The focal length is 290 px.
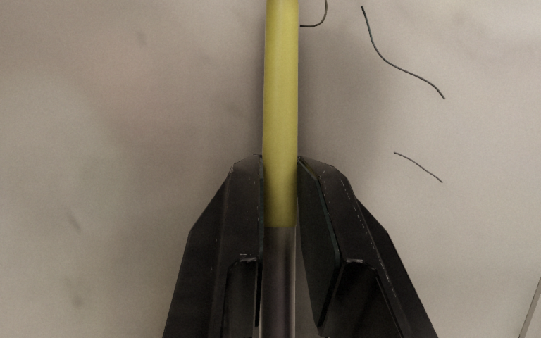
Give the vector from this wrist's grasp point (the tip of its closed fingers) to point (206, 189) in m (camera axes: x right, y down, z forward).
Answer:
(-0.028, 0.011, 0.010)

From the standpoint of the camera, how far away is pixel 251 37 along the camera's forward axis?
119 millimetres

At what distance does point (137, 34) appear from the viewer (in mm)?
116

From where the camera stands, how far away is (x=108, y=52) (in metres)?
0.115

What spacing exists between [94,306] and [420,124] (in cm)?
14.5

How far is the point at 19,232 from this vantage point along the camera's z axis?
0.107 metres

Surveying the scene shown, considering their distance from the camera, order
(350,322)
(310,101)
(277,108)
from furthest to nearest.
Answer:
(310,101)
(277,108)
(350,322)

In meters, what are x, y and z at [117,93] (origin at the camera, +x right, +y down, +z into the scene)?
(-0.060, -0.029, 0.114)

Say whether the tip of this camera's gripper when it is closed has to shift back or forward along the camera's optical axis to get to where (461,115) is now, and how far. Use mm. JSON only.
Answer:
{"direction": "forward", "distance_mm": 20}

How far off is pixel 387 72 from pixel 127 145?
0.109 metres

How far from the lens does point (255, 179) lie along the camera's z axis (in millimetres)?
70

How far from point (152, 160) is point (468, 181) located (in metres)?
0.128

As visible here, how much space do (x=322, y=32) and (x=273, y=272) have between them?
3.79 inches

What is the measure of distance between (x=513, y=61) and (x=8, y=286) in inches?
8.64

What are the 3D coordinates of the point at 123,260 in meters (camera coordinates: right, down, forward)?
(-0.055, 0.034, 0.109)

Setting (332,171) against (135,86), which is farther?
(135,86)

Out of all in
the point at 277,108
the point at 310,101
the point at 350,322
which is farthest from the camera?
the point at 310,101

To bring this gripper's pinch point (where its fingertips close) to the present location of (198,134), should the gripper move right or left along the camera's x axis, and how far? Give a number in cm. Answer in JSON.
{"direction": "left", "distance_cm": 3.1}

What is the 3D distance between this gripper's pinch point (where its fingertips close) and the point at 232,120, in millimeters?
27

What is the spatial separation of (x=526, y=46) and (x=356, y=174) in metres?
0.096

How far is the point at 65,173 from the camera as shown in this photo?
4.32 inches

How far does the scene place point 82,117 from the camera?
112mm

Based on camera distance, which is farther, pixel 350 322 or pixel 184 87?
pixel 184 87

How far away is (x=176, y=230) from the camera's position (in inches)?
4.36

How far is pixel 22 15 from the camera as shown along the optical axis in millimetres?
114

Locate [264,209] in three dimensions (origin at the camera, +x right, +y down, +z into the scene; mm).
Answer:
(-2, 13, 94)
